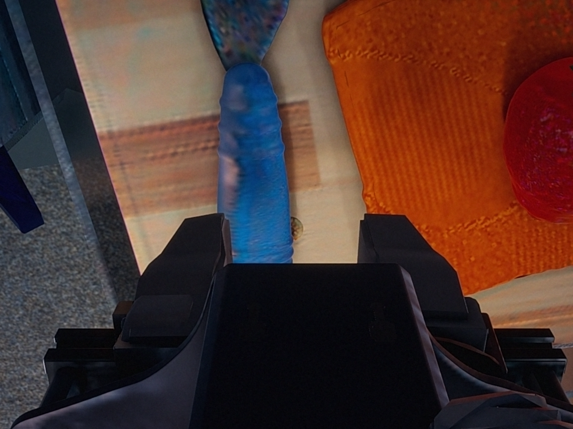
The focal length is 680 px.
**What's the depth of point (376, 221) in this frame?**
0.16 meters.

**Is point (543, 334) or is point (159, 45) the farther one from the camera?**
Point (159, 45).

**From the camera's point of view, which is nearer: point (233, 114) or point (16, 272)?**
Point (233, 114).

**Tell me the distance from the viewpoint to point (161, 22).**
0.19 meters.

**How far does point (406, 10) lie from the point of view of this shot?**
0.18 meters.

